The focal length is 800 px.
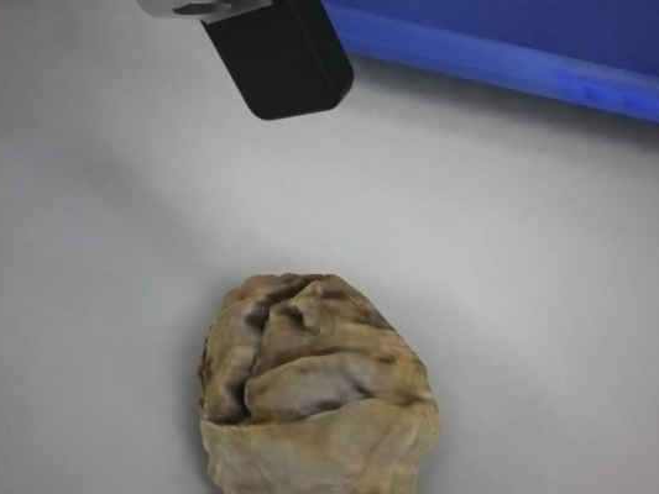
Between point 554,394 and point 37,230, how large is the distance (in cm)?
19.0

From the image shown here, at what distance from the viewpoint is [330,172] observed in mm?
313

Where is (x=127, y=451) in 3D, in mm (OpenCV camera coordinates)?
(-63, 64, 249)

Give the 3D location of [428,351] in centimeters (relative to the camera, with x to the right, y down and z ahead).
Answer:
(3.4, 3.6, 27.8)

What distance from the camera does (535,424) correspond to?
269mm

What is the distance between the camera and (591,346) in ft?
0.939

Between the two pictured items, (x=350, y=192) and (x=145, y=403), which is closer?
(x=145, y=403)

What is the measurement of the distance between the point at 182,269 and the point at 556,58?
16.4cm

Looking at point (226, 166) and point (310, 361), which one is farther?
point (226, 166)

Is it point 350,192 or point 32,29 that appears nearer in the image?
point 350,192

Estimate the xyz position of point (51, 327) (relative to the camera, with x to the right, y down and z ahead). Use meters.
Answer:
(-0.093, 0.027, 0.267)

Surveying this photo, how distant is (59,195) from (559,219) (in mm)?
189

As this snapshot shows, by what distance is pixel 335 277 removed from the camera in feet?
0.834

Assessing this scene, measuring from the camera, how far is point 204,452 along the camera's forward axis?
252 millimetres

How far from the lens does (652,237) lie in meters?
0.314

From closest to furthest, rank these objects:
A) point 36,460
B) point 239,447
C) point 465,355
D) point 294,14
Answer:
1. point 294,14
2. point 239,447
3. point 36,460
4. point 465,355

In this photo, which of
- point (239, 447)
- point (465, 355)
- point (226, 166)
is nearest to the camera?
point (239, 447)

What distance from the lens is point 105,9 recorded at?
1.126 ft

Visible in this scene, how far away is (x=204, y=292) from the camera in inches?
11.03

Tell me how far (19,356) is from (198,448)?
6.7 cm

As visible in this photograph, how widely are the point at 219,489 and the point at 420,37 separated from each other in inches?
7.12

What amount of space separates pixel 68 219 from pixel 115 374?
6.4 centimetres

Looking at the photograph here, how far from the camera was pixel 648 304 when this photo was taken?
29.8cm
